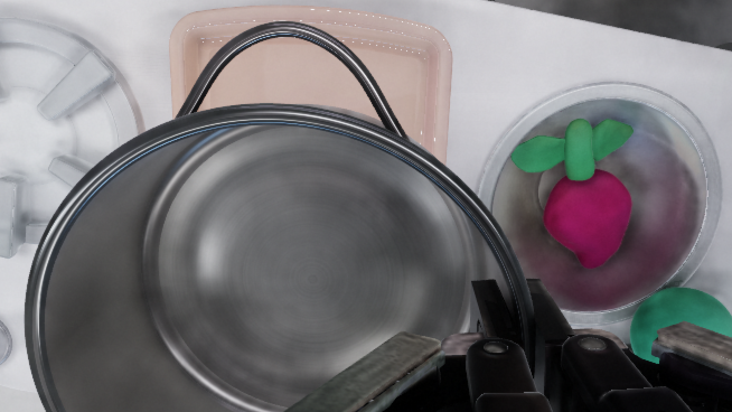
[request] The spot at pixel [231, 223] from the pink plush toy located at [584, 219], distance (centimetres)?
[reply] 28.5 cm
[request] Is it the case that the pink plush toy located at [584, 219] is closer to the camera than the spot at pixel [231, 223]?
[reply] No
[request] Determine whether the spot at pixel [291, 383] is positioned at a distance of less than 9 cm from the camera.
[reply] No
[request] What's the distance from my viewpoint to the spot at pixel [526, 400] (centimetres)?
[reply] 9.7 cm
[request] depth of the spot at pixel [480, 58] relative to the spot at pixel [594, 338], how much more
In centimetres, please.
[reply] 24.5 cm
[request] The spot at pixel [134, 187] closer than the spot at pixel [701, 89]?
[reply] Yes
